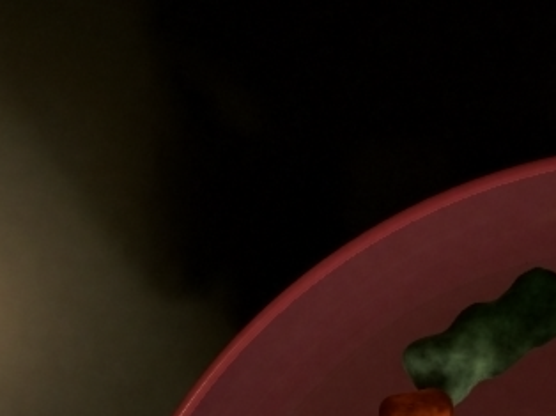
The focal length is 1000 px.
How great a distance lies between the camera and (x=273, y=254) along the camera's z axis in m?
0.175

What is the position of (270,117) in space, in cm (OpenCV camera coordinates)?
(-0.1, -1.6, 17.4)

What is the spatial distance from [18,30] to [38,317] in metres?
0.050

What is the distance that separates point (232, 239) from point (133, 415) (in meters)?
0.036

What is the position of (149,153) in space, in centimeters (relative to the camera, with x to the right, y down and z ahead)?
(-2.2, -1.0, 17.3)

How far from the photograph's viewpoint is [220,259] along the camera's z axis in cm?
17.5

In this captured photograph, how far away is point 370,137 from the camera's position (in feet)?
0.572

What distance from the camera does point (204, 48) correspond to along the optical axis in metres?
0.173

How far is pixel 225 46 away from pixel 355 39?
0.023m

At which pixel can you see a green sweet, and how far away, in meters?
[473,356], 0.166 meters

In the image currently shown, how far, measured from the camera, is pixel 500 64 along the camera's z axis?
17.4cm

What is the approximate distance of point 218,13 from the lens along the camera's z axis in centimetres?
17.2

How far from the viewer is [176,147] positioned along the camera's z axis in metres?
0.173

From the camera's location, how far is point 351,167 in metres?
0.175

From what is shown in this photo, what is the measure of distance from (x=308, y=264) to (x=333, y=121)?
25 mm
